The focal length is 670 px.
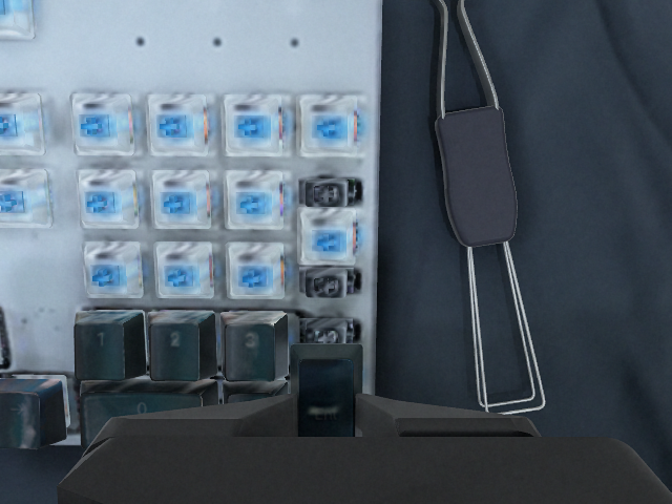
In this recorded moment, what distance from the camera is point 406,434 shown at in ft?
0.28

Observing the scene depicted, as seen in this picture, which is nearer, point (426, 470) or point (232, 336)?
point (426, 470)

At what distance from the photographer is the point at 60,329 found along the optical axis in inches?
7.24

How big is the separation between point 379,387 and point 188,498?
12.6 centimetres

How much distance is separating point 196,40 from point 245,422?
0.11 m

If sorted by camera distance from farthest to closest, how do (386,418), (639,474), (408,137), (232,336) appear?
(408,137) → (232,336) → (386,418) → (639,474)

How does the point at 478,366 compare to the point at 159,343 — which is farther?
the point at 478,366

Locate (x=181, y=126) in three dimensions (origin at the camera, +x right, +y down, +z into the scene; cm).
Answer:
(-3.8, -3.1, 16.5)

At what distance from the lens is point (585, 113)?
194 millimetres

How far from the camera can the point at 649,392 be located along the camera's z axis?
19.6cm

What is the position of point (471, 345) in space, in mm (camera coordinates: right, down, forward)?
(40, 28, 197)

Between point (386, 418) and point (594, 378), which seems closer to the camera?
point (386, 418)

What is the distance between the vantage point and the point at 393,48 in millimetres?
193

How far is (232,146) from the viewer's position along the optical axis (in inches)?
6.56

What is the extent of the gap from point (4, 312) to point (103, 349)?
0.04m

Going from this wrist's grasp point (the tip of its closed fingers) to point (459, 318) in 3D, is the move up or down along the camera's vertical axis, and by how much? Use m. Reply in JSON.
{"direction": "up", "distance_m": 0.021}

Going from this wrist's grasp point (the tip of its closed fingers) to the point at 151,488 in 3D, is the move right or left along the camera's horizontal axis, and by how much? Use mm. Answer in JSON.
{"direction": "left", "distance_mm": 19}

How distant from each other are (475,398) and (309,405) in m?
0.06

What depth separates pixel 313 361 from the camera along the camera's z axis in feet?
0.52

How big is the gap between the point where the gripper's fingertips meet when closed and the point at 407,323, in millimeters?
45

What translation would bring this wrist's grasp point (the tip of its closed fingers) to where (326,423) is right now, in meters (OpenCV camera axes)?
(0.000, 0.000, -0.003)

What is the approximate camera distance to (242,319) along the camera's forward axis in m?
0.17

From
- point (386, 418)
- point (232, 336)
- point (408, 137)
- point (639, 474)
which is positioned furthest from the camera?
point (408, 137)

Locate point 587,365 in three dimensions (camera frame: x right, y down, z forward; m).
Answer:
(0.074, 0.033, 0.197)

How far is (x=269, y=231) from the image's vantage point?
0.583ft

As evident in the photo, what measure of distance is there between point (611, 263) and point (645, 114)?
4.4 centimetres

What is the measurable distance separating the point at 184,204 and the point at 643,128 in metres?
0.13
